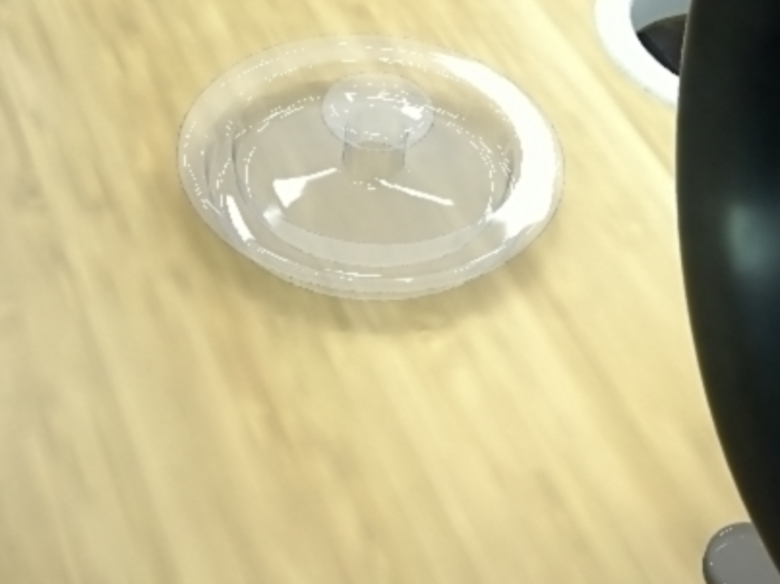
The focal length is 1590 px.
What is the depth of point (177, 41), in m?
0.423
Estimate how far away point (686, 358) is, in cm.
36.0
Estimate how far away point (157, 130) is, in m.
0.395
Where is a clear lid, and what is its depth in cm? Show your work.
Location: (324, 130)
Endpoints: (176, 153), (564, 181)
Apparent size = sqrt((564 - 176)^2 + (181 - 153)^2) = 389 px
True size: about 9.0 cm
Depth = focal length * true size / apparent size = 1590 * 9.0 / 389 = 36.8 cm
